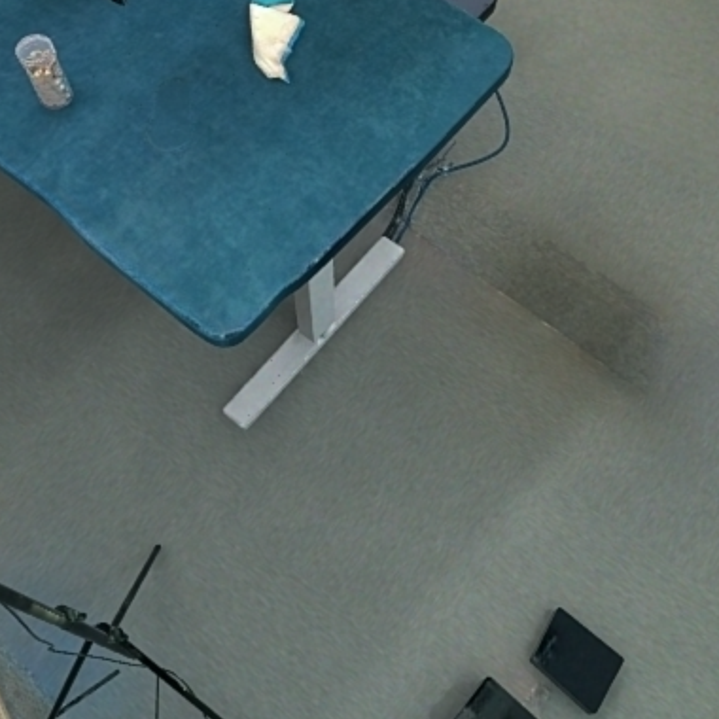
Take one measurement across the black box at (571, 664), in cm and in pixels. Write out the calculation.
Actual span ≈ 12.5 cm
Edges: (556, 684), (595, 636)
Span in pixels = √((595 - 556)² + (684 - 636)²) = 62 px
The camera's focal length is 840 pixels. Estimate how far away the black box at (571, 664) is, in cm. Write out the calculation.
Distance = focal length · actual span / span in pixels = 840 · 12.5 / 62 = 169.4 cm
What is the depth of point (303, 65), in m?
1.349
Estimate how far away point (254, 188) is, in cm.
125.3
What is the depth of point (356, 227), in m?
1.227
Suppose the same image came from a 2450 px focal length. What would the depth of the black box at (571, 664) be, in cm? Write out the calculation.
Distance = focal length · actual span / span in pixels = 2450 · 12.5 / 62 = 494.0 cm
